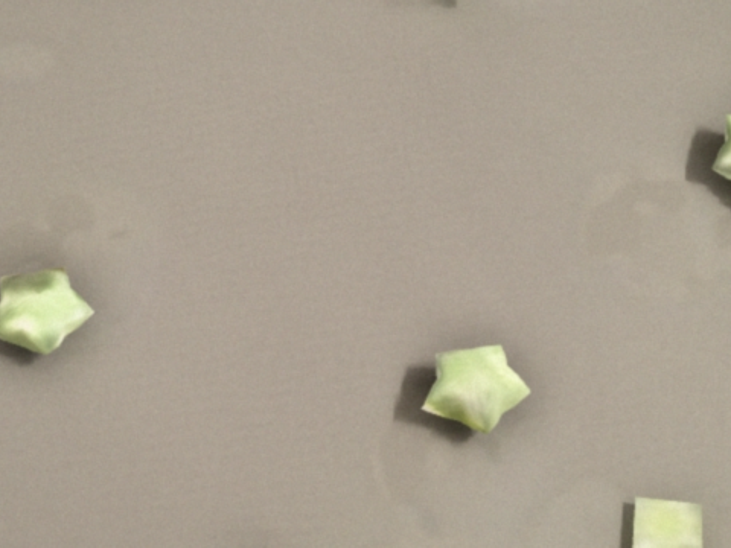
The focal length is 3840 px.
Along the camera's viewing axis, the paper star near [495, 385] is 589 mm out.
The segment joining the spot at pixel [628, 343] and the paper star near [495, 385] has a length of 27 mm.
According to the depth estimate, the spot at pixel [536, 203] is 618 mm from the camera.
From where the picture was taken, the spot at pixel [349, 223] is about 615 mm away.
